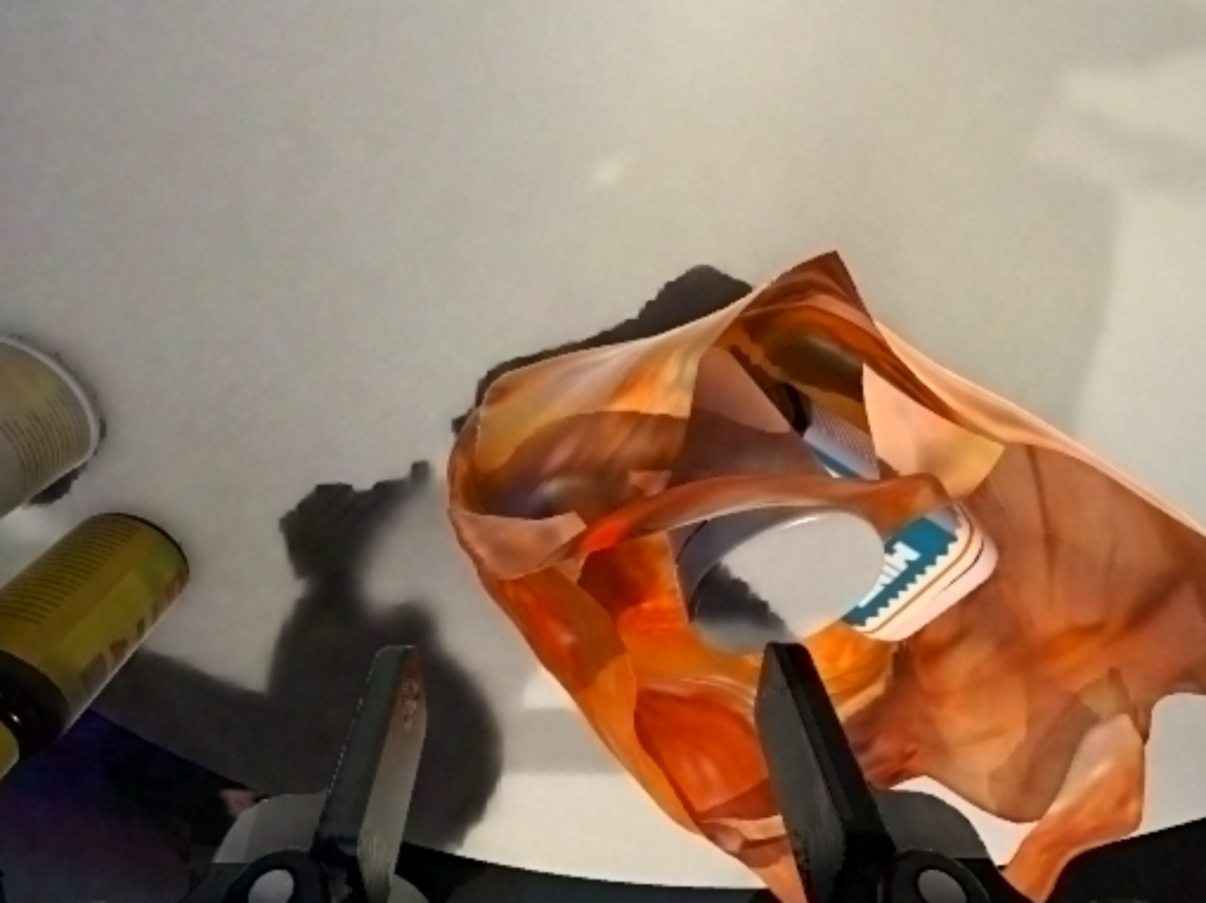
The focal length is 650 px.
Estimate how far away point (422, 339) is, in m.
0.235
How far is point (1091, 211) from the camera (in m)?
0.207
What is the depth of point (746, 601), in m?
0.131
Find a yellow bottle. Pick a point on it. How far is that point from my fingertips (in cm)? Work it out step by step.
Where the fingertips would meet: pixel (589, 661), depth ≈ 12.4 cm
Yellow bottle: pixel (100, 603), depth ≈ 24.2 cm
Forward = object depth - fingertip depth = 24.2 - 12.4 = 11.8 cm
Right of the fingertips ≈ -17.7 cm
Down from the fingertips ≈ 0.8 cm
Total distance = √(forward² + right² + down²) = √(11.8² + (-17.7)² + 0.8²) = 21.3 cm
